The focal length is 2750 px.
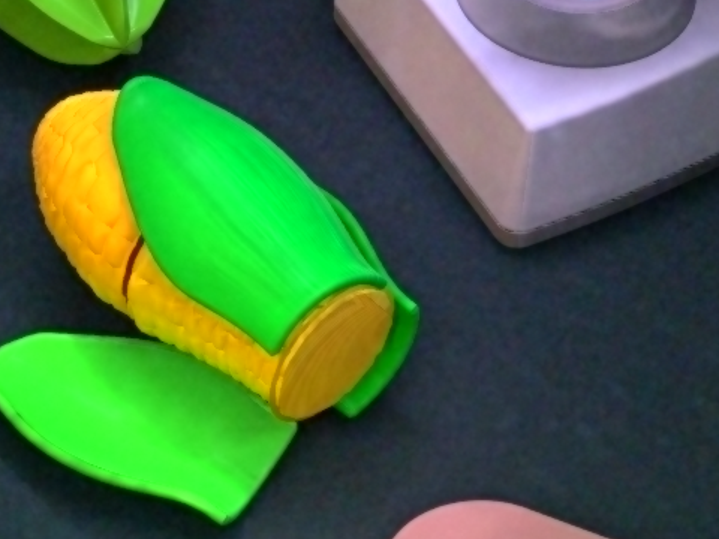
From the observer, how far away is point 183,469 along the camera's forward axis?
19.03 inches

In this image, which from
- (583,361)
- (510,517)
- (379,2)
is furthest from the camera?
(379,2)

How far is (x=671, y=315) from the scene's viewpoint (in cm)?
52.0

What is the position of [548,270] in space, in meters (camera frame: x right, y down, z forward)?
(0.036, 0.000, 0.527)

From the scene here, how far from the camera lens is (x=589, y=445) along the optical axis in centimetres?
49.6

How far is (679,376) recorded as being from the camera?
50.9 centimetres

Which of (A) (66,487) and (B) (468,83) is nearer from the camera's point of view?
(A) (66,487)

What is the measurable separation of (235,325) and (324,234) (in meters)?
0.023

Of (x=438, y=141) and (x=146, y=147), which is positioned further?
(x=438, y=141)

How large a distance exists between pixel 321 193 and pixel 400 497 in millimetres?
56

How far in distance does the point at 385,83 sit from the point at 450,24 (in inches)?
1.08

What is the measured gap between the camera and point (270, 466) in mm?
486

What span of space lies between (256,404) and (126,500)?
0.028m

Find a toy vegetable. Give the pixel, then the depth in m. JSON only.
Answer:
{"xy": [57, 402], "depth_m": 0.494}

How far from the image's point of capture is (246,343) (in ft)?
1.558

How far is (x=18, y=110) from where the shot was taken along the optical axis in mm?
552

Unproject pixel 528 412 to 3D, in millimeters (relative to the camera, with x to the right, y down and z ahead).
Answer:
(31, 26, 501)

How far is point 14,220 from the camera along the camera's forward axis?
53.1 cm
